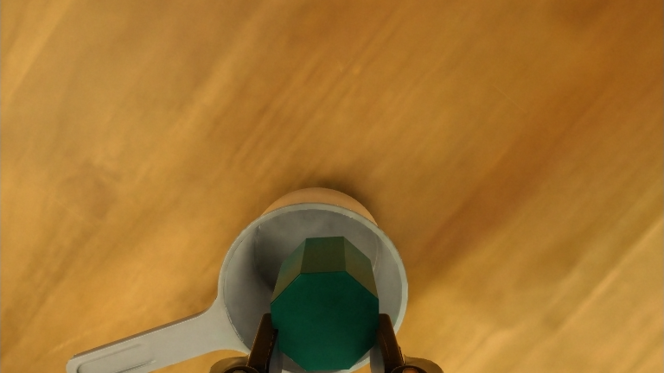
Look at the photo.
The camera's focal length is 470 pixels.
Out of the green block at column 321, row 271 and point column 71, row 328, the one further from the camera is point column 71, row 328.
In this image, the depth of point column 9, row 362 is roughly 0.29 meters.
How much farther point column 80, row 262 is than point column 404, row 312 from the camera: 0.06 meters.
